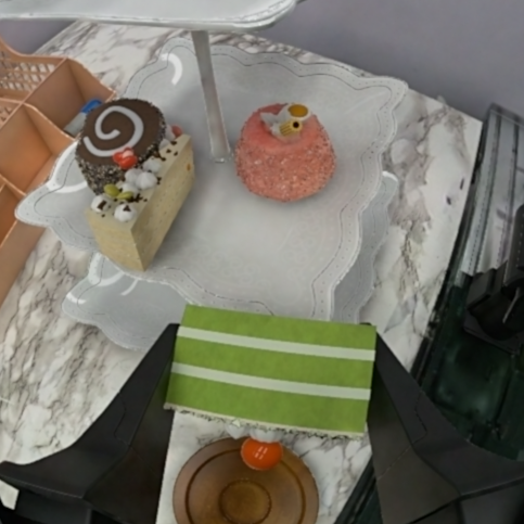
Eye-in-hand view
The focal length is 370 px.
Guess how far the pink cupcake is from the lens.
185 millimeters
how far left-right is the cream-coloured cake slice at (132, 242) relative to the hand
58 millimeters left
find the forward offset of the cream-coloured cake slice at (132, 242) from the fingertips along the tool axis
40 millimeters
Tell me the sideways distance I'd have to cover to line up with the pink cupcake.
6 millimeters right
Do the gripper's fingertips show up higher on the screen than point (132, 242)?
no
